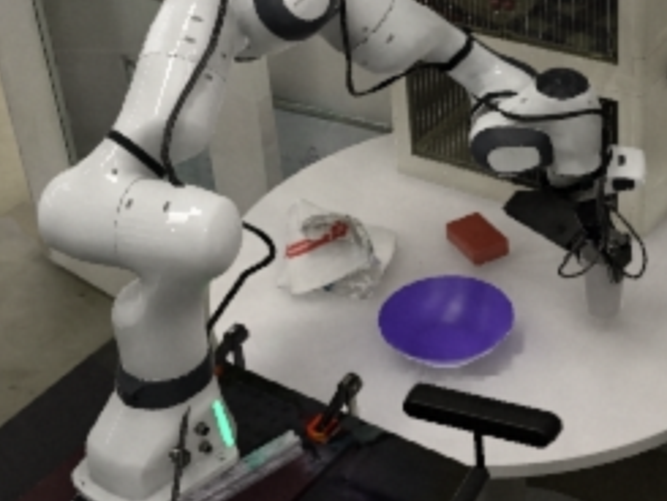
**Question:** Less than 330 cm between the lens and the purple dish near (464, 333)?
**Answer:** yes

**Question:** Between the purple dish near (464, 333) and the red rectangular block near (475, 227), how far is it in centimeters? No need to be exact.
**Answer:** about 23 cm

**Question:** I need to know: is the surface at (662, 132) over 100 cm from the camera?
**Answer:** yes

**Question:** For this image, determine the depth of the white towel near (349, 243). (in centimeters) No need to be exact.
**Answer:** about 236 cm

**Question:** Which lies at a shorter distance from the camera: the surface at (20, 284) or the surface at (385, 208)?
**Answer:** the surface at (385, 208)

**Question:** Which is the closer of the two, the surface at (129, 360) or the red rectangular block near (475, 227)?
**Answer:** the surface at (129, 360)

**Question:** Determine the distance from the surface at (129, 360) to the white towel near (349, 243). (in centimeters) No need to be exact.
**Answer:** about 61 cm

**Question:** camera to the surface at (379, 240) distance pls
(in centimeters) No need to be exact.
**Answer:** about 246 cm

